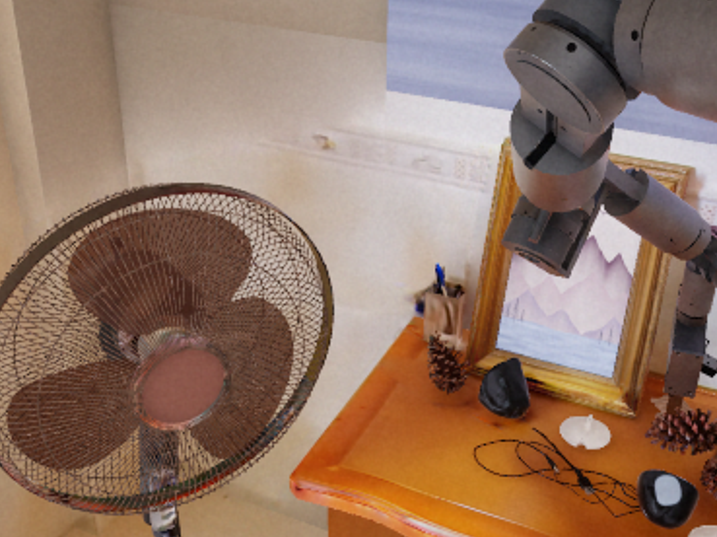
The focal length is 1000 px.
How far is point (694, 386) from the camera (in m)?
1.44
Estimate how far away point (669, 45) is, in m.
0.71
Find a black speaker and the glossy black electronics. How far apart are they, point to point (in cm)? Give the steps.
Black speaker: at (513, 395), depth ≈ 153.5 cm
Glossy black electronics: at (671, 501), depth ≈ 131.8 cm
Offset in the image plane ≈ 19.7 cm
Depth offset = 153.5 - 131.8 = 21.7 cm
Distance = √(offset in the image plane² + depth offset²) = √(19.7² + 21.7²) = 29.3 cm
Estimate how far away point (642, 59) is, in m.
0.74
